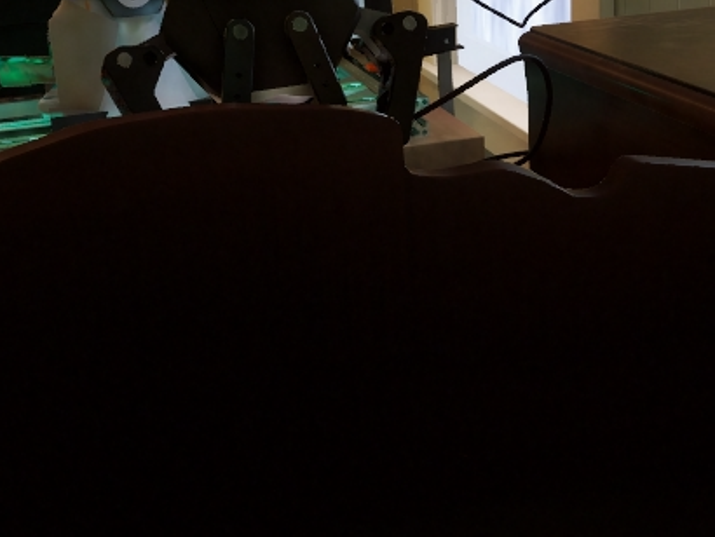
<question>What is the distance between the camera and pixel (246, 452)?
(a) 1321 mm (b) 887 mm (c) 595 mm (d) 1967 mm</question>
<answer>c</answer>
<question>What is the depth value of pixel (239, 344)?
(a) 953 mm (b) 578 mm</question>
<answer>b</answer>
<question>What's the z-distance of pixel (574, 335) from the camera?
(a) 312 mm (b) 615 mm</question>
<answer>b</answer>
